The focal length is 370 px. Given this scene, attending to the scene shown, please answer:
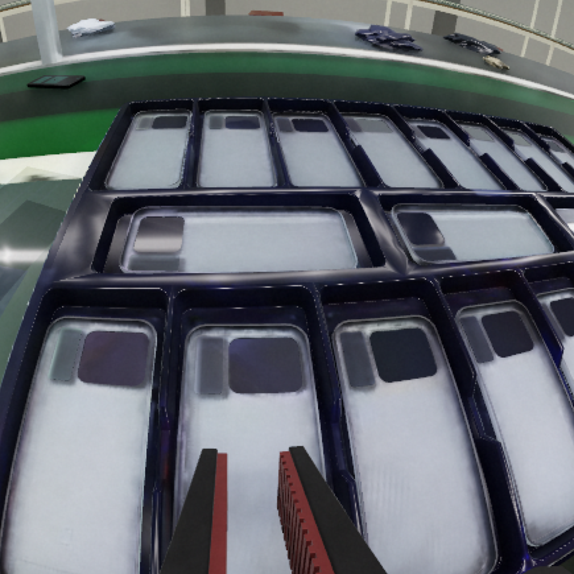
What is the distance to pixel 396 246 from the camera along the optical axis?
0.20 metres

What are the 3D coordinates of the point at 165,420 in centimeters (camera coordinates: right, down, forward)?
(-4.5, 5.3, 13.2)

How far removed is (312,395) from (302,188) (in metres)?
0.13

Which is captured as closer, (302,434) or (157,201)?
(302,434)

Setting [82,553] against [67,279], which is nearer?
[82,553]

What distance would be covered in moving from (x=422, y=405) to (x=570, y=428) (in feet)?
0.30

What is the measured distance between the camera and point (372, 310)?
18.7cm

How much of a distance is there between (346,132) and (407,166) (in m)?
0.06

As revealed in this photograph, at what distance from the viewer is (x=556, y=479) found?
0.13 m

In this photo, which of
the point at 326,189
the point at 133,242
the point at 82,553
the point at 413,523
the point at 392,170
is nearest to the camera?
the point at 82,553

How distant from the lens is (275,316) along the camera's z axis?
17.9 cm

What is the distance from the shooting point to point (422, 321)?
0.18m

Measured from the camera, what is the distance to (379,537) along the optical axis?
0.381ft

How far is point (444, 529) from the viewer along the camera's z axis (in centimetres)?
11.8

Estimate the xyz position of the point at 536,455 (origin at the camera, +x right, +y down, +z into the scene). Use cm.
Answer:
(12.0, 8.4, 13.7)

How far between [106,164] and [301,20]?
95.4 centimetres

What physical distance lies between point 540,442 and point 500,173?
0.23 meters

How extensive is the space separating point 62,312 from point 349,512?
0.518 feet

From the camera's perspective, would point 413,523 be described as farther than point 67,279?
No

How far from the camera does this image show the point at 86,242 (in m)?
0.18

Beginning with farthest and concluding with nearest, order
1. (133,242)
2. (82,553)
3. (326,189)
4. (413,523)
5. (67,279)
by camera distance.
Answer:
(326,189) > (133,242) > (67,279) > (413,523) > (82,553)

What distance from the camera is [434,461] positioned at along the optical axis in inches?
5.40

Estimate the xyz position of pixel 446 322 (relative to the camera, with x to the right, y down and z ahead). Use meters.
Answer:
(0.080, 0.020, 0.174)
